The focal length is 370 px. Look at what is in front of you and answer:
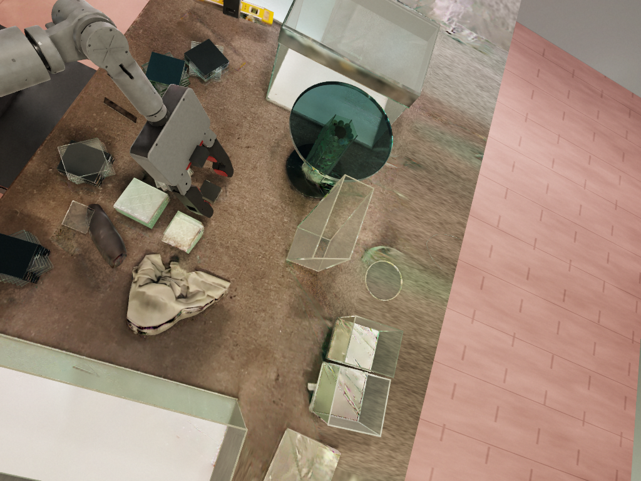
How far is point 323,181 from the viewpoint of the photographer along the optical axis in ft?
3.67

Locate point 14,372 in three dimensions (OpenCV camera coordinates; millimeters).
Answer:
(-671, 289, 811)

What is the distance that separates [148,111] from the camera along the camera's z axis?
0.66m

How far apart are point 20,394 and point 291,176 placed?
2.709 ft

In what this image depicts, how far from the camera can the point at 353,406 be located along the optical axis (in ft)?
3.27

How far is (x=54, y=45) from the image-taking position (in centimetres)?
53.3

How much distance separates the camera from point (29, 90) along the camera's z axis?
1261mm

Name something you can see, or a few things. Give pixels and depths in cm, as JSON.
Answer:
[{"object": "tall clear glass vase", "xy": [322, 227], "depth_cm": 75.7}, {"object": "small glass tank", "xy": [345, 396], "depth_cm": 99.6}, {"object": "crumpled cloth rag", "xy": [148, 302], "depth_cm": 88.7}, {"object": "round glass stand", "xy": [338, 113], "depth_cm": 89.0}]

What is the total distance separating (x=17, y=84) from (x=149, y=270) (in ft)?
1.61

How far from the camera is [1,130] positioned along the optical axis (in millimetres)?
1209

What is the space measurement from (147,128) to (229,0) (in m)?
0.48

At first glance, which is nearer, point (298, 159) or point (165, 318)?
point (165, 318)

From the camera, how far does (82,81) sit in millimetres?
1317

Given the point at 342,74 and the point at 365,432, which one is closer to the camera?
the point at 365,432

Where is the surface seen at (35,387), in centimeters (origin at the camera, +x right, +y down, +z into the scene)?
(-62.8, 32.5, 81.6)

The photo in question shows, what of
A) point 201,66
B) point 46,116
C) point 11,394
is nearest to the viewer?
point 11,394

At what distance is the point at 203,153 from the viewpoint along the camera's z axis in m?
0.80

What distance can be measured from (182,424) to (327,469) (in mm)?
371
